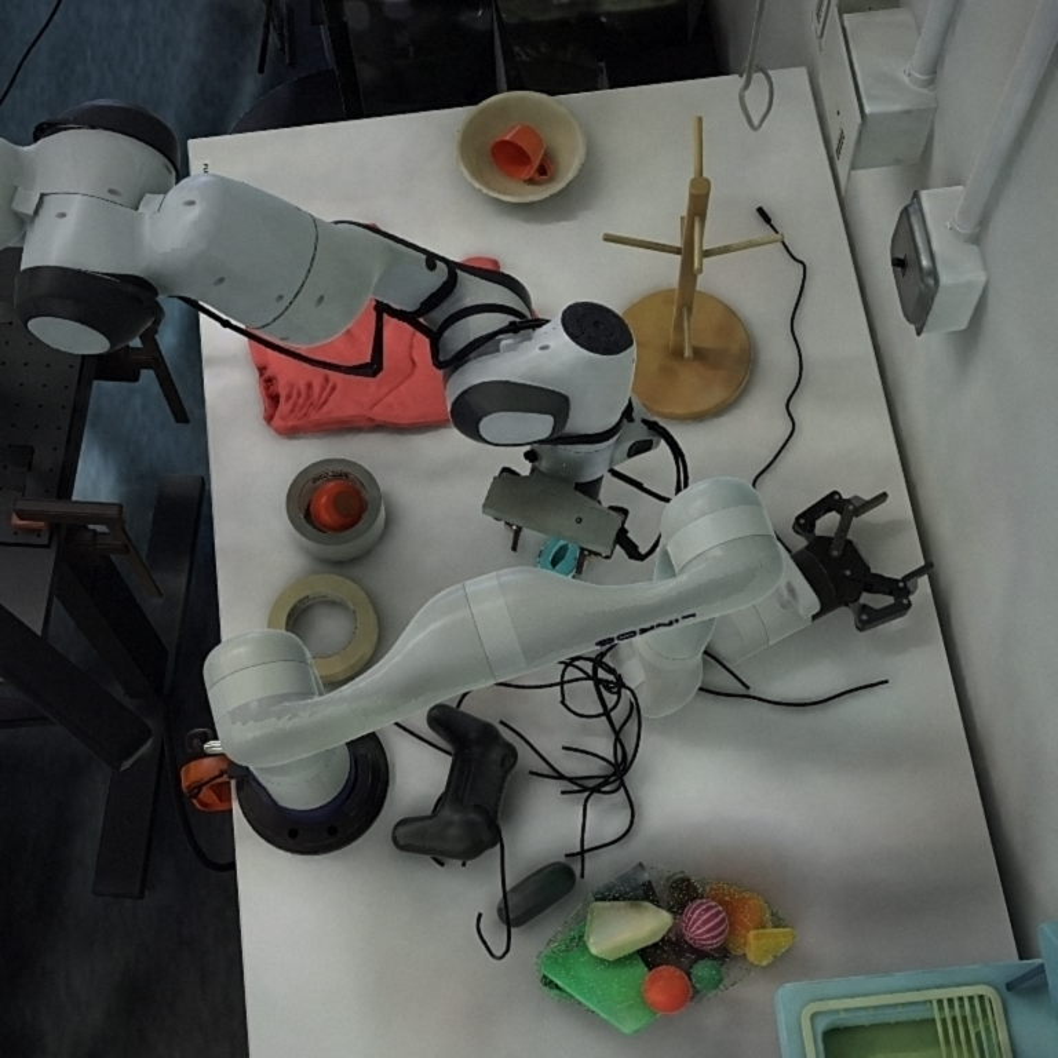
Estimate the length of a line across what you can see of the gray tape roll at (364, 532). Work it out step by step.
Actual size ≈ 11.2 cm
Opposite edges: (319, 460), (352, 557)
Size in pixels = √((352 − 319)² + (557 − 460)²) = 102 px
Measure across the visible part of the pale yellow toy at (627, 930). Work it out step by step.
Actual size ≈ 7.8 cm
Opposite edges: (585, 930), (666, 930)
Size in pixels = 666 − 585 = 81 px
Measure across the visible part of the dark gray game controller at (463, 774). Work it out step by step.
Actual size ≈ 14.6 cm
Opposite edges: (439, 858), (480, 718)
Size in pixels = √((480 − 439)² + (858 − 718)²) = 146 px
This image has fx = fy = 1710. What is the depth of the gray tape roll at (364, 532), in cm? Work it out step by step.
Distance = focal length × actual size / size in pixels = 1710 × 11.2 / 102 = 187.8 cm
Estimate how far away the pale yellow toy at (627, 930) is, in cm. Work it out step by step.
Distance = focal length × actual size / size in pixels = 1710 × 7.8 / 81 = 164.7 cm
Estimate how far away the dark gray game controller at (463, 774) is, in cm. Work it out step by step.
Distance = focal length × actual size / size in pixels = 1710 × 14.6 / 146 = 171.0 cm
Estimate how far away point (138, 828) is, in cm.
251.0
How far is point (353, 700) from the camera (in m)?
1.44
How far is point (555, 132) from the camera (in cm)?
205.6
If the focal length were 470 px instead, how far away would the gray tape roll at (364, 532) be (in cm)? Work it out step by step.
Distance = focal length × actual size / size in pixels = 470 × 11.2 / 102 = 51.6 cm
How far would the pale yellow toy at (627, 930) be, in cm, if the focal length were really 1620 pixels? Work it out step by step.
Distance = focal length × actual size / size in pixels = 1620 × 7.8 / 81 = 156.0 cm
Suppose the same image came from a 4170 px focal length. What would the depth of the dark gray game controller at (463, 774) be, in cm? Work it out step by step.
Distance = focal length × actual size / size in pixels = 4170 × 14.6 / 146 = 417.0 cm
